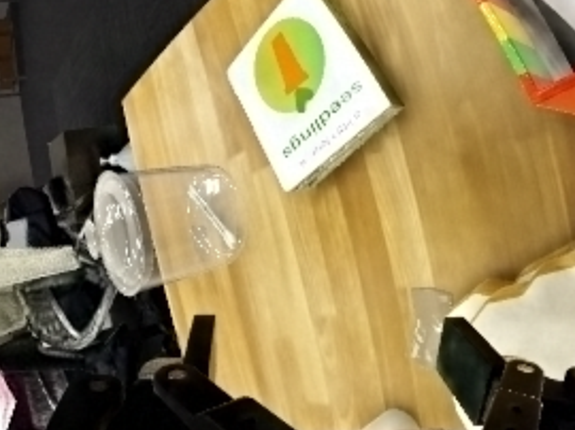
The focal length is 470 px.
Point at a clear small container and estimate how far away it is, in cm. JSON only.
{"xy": [194, 233], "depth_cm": 32.5}
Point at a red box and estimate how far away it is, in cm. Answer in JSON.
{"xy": [535, 67], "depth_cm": 9.7}
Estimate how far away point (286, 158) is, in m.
0.279
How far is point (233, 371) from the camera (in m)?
0.437
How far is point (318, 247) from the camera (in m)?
0.305
